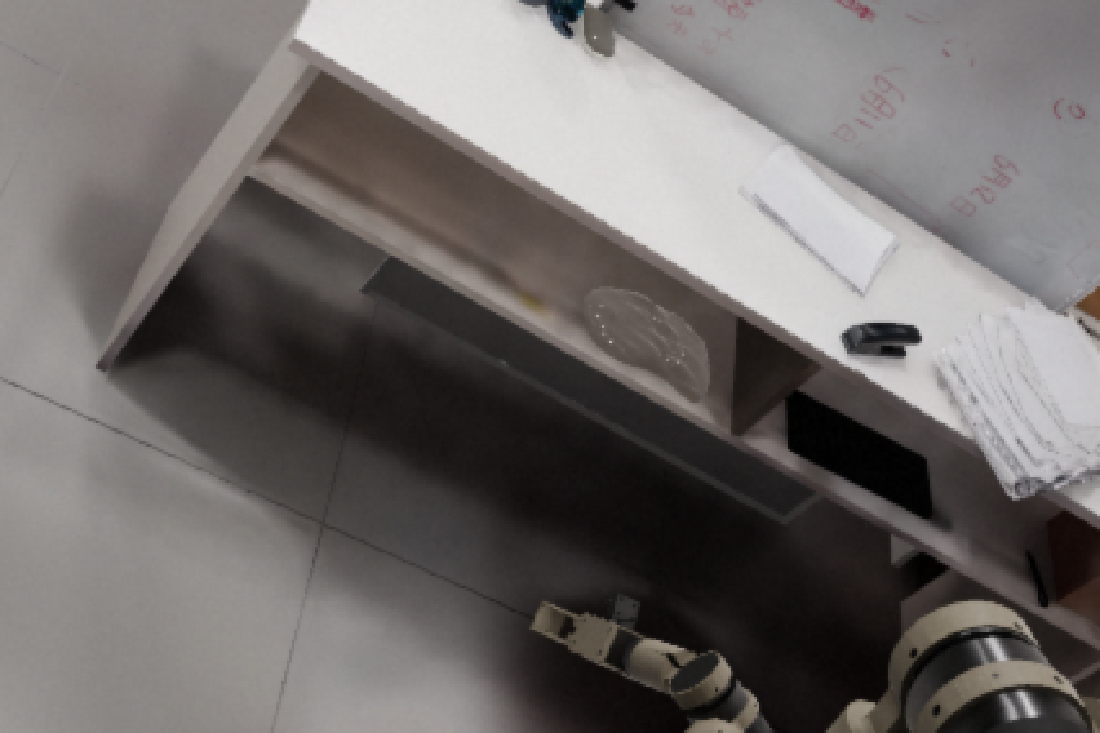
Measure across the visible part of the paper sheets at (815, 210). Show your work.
Physical span ≈ 19.8 cm
Endpoints: (772, 173), (876, 263)
Span in the image = √((876 - 772)² + (263 - 173)²) = 138 px
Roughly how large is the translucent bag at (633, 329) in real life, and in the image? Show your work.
Physical span ≈ 21.4 cm
Endpoints: (583, 301), (709, 372)
Span in the image = √((709 - 583)² + (372 - 301)²) = 145 px
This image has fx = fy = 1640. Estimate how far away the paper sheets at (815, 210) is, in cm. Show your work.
Depth = focal length · physical span / span in the image = 1640 · 19.8 / 138 = 235.3 cm
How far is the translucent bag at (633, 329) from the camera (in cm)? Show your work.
Depth = focal length · physical span / span in the image = 1640 · 21.4 / 145 = 242.0 cm
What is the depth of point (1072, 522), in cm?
258.0
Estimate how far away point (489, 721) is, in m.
2.365
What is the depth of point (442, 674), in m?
2.366
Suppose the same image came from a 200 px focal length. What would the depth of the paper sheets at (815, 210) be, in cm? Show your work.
Depth = focal length · physical span / span in the image = 200 · 19.8 / 138 = 28.7 cm
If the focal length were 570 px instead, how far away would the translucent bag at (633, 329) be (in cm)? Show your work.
Depth = focal length · physical span / span in the image = 570 · 21.4 / 145 = 84.1 cm
